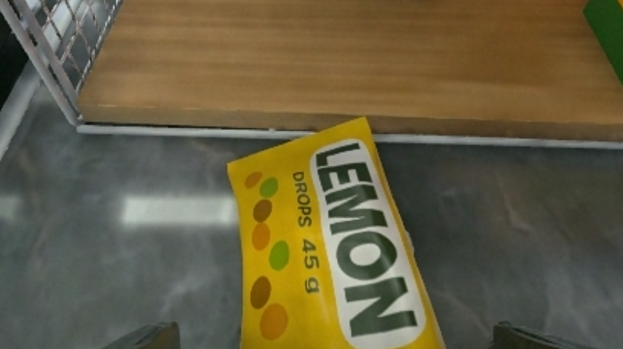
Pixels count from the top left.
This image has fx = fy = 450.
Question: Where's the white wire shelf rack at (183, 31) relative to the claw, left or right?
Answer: Left

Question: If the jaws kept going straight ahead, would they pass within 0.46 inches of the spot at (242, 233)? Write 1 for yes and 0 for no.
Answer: 0

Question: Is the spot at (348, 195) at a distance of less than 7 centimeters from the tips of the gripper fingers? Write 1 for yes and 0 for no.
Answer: 1

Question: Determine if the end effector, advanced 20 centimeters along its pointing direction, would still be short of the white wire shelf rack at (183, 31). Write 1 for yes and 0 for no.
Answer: 0

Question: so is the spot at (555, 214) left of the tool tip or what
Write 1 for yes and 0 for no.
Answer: 0

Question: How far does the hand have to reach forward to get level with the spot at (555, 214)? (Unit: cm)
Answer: 4.8 centimeters

